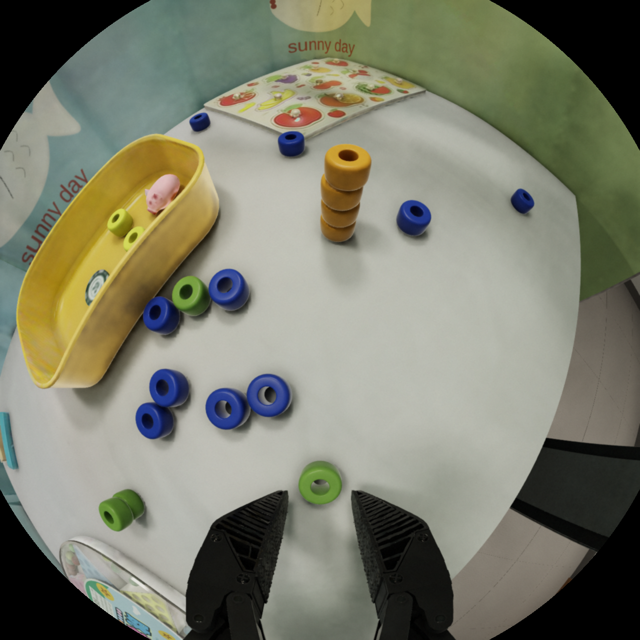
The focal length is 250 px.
(1) I want to know how far the fruit peg puzzle board at pixel <249, 113> is from the green bead at pixel <315, 468>.
Solution: Looks like 39.1 cm.
(2) The green bead at pixel <315, 468> — depth?
Solution: I'd say 13.4 cm.
(3) Is the fruit peg puzzle board at pixel <249, 113> in excess of 11 cm from the lens? Reply YES or NO.
Solution: YES
(4) When you look at this photo, can you tell me which of the two, the blue bead at pixel <162, 382> or the spot at pixel <265, 100>, is positioned farther away from the camera that took it?
Solution: The more distant is the spot at pixel <265, 100>.
(5) Of the spot at pixel <478, 332> and the spot at pixel <297, 118>, which has the smaller depth?
Solution: The spot at pixel <478, 332> sits closer.
(6) I need to know which is nearer the camera, the spot at pixel <147, 184> or the spot at pixel <322, 209>.
Solution: The nearer one is the spot at pixel <322, 209>.
(7) If I drew a straight line from the blue bead at pixel <162, 382> to the spot at pixel <478, 332>, how long would it be?
Solution: About 24.6 cm apart.
(8) Tell me the distance between the camera and the spot at pixel <256, 389>.
Solution: Estimated at 14.6 cm.
